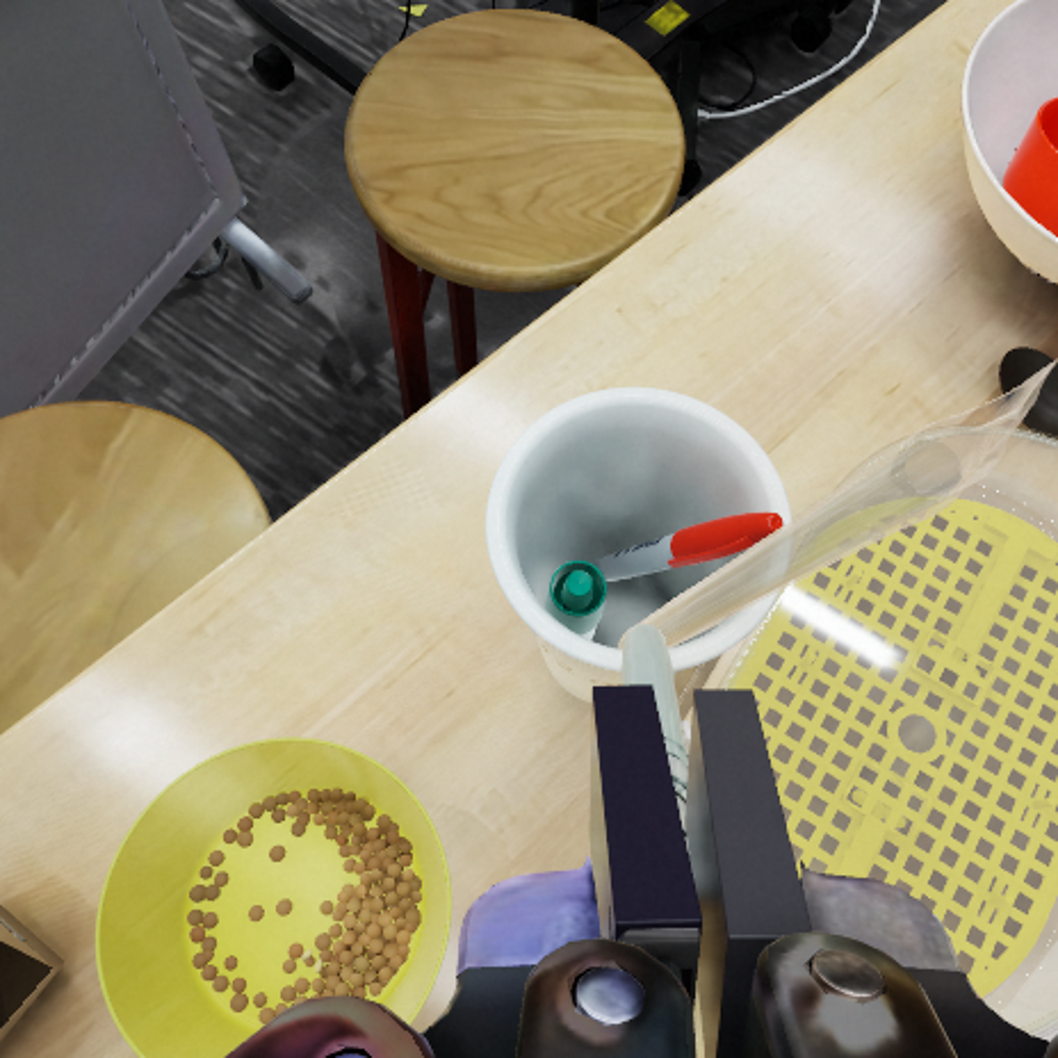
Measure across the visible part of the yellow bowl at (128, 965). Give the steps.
Real span ≈ 12.0 cm
Edge pixels: (95, 949), (444, 851)
Apparent span = √((444 − 95)² + (949 − 851)²) = 362 px
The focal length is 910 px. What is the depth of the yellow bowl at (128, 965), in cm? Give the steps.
Depth = focal length × real span / apparent span = 910 × 12.0 / 362 = 30.2 cm
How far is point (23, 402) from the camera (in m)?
1.16
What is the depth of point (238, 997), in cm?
34.1
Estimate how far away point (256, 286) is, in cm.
155.1
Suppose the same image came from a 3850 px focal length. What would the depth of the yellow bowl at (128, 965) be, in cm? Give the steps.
Depth = focal length × real span / apparent span = 3850 × 12.0 / 362 = 127.6 cm
